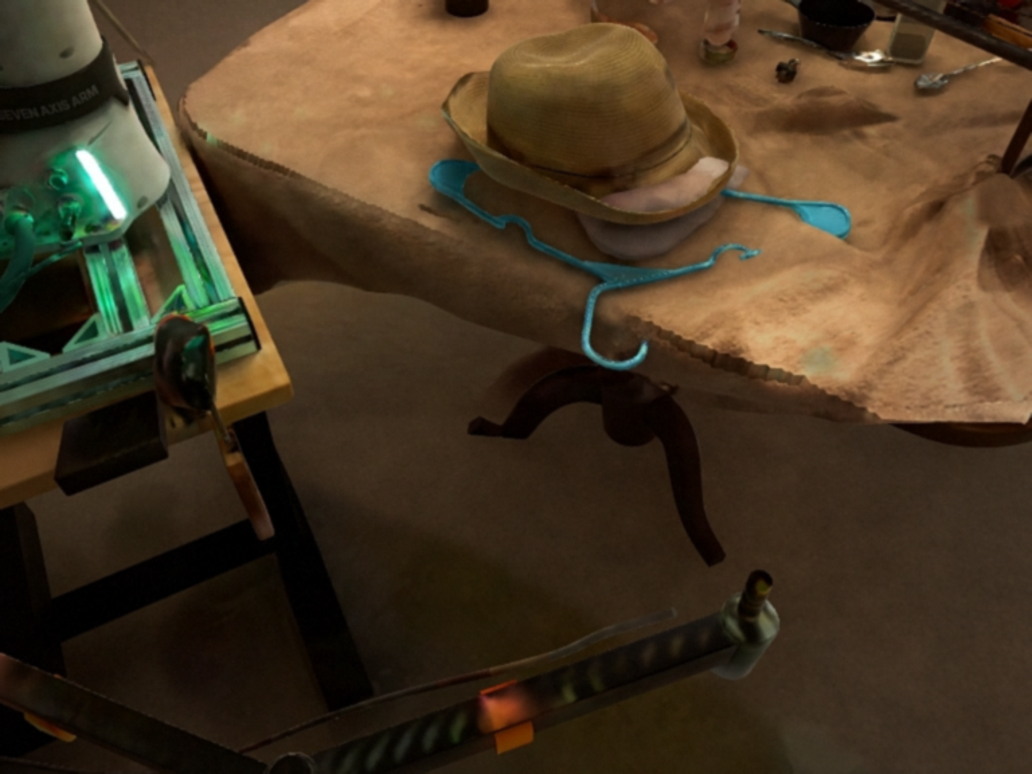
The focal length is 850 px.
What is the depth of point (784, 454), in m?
1.611
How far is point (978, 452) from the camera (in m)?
1.611
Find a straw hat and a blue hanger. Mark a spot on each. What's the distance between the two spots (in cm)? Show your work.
Straw hat: pixel (590, 143), depth: about 78.8 cm
Blue hanger: pixel (616, 274), depth: about 78.4 cm
Difference in the image plane: about 12.5 cm
Depth difference = 78.8 - 78.4 = 0.4 cm
Distance = sqrt(difference in the image plane^2 + depth difference^2) = sqrt(12.5^2 + 0.4^2) = 12.5 cm
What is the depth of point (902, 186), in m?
0.883
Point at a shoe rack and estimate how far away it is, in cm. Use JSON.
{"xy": [938, 23], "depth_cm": 81.4}
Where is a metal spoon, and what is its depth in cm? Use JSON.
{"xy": [867, 57], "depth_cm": 104.1}
